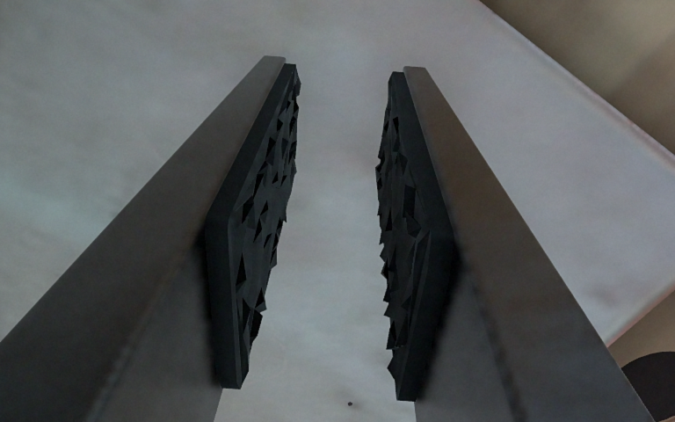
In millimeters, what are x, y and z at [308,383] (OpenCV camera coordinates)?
(-11, 66, 178)

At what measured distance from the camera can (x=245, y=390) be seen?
17.9 centimetres

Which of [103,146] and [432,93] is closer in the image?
[432,93]

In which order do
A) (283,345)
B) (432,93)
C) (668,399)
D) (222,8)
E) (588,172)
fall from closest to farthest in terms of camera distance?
(432,93)
(222,8)
(588,172)
(283,345)
(668,399)

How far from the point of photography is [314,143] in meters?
0.136

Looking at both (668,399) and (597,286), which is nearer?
(597,286)

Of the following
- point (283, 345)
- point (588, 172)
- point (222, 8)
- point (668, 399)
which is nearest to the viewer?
point (222, 8)

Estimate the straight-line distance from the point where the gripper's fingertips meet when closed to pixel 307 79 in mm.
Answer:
46

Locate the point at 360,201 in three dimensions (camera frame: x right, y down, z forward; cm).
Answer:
(0.7, -0.3, 14.4)

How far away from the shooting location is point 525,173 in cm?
14.1

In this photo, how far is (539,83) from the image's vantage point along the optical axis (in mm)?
129

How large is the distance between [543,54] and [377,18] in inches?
1.83

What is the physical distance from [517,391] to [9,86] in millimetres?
149

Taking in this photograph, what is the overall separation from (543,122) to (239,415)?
15.4cm

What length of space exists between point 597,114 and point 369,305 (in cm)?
9.2

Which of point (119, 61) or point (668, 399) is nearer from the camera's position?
point (119, 61)

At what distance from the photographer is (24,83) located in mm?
127

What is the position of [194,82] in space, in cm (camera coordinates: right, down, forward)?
(-3.9, -3.5, 12.8)

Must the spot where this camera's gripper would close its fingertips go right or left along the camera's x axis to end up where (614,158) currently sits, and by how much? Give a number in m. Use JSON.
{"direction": "right", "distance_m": 0.083}

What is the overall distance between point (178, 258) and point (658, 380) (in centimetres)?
23.6

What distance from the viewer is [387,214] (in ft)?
0.226

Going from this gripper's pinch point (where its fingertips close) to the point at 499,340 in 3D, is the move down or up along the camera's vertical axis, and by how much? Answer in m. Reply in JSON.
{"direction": "down", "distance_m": 0.024}

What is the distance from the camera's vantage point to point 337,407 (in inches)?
7.22

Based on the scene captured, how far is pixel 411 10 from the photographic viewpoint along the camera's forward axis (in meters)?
0.121

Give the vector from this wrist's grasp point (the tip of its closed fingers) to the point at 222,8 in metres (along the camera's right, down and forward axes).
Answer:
(-0.030, -0.036, 0.032)

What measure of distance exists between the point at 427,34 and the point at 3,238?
0.144 metres

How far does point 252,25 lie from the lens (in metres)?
0.122
